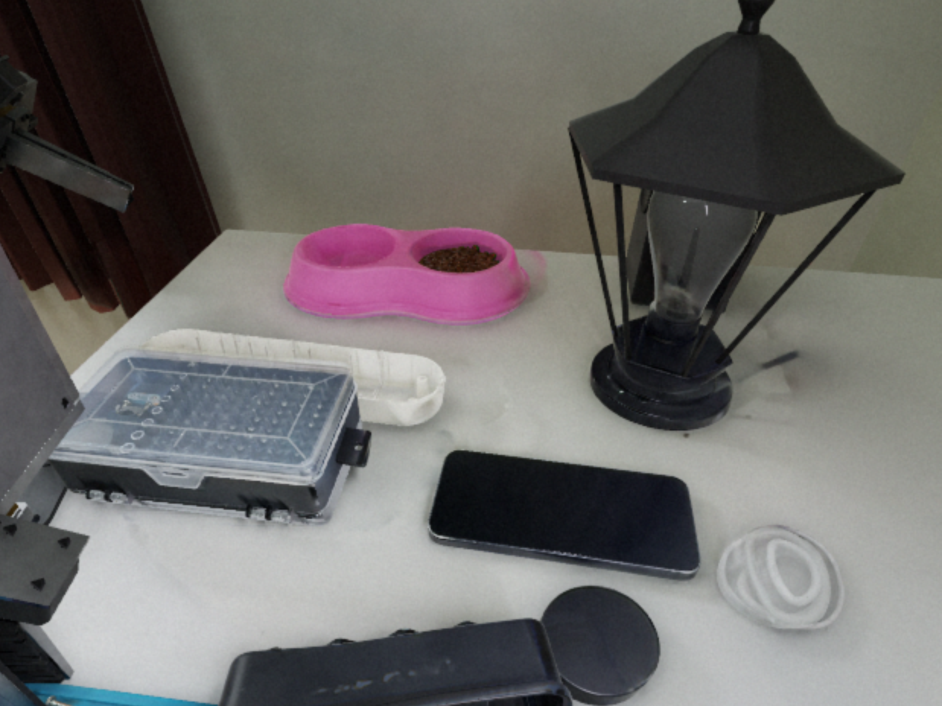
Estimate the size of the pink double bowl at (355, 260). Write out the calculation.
Physical size ≈ 21.4 cm
Edges: (289, 269), (529, 279)
Size in the image = √((529 - 289)² + (279 - 269)²) = 240 px
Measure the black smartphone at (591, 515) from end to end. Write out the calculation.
Physical size ≈ 14.7 cm
Edges: (435, 492), (695, 531)
Size in the image = √((695 - 435)² + (531 - 492)²) = 263 px
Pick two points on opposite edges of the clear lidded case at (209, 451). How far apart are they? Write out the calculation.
Physical size ≈ 10.0 cm
Edges: (202, 512), (221, 351)
Size in the image = √((221 - 202)² + (512 - 351)²) = 162 px
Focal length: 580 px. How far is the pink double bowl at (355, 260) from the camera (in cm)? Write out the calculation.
Depth = focal length · physical size / size in the image = 580 · 21.4 / 240 = 51.7 cm
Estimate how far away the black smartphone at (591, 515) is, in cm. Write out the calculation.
Depth = focal length · physical size / size in the image = 580 · 14.7 / 263 = 32.4 cm
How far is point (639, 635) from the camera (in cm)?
27.4
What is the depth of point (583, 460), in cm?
37.7
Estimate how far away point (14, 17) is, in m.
0.724
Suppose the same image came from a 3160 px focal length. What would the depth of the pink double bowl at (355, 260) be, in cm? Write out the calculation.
Depth = focal length · physical size / size in the image = 3160 · 21.4 / 240 = 281.8 cm
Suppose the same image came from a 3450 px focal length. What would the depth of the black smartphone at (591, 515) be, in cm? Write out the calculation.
Depth = focal length · physical size / size in the image = 3450 · 14.7 / 263 = 192.8 cm
